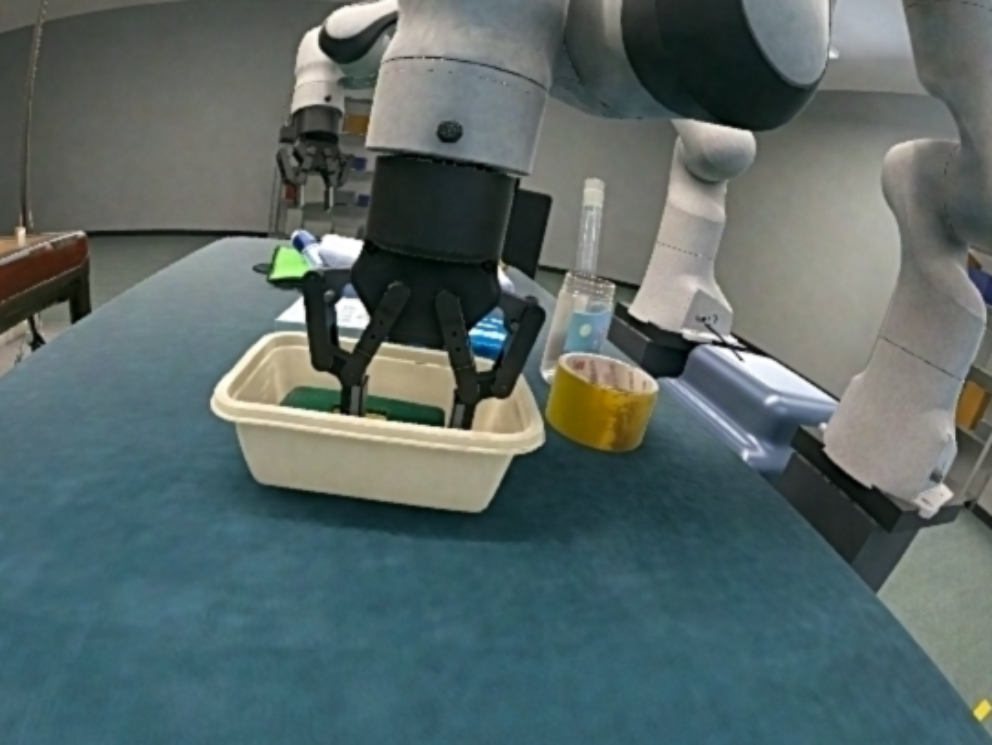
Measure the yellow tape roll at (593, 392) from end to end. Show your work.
Real size ≈ 8.6 cm
Endpoints: (552, 386), (649, 418)
Apparent size = sqrt((649 - 552)^2 + (418 - 386)^2) = 102 px
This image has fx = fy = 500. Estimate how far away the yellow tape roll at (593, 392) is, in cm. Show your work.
Depth = focal length * real size / apparent size = 500 * 8.6 / 102 = 42.2 cm
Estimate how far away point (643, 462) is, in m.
0.400
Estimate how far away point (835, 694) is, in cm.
20.2
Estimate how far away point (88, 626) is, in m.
0.159
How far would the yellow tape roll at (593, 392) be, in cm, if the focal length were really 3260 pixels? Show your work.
Depth = focal length * real size / apparent size = 3260 * 8.6 / 102 = 274.9 cm
